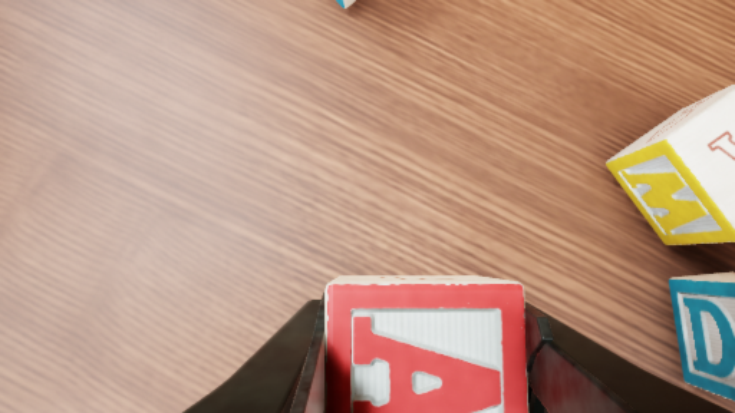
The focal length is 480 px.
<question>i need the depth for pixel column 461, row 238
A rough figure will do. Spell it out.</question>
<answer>Fourteen centimetres.</answer>
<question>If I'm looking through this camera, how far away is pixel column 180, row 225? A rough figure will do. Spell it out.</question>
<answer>Fourteen centimetres.</answer>
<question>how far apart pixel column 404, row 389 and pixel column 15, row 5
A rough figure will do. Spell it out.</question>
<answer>Seventeen centimetres.</answer>
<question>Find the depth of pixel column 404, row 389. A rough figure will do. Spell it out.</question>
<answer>Seven centimetres.</answer>
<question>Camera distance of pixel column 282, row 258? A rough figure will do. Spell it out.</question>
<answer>Fourteen centimetres.</answer>
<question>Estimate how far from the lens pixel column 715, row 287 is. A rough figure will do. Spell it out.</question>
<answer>Twelve centimetres.</answer>
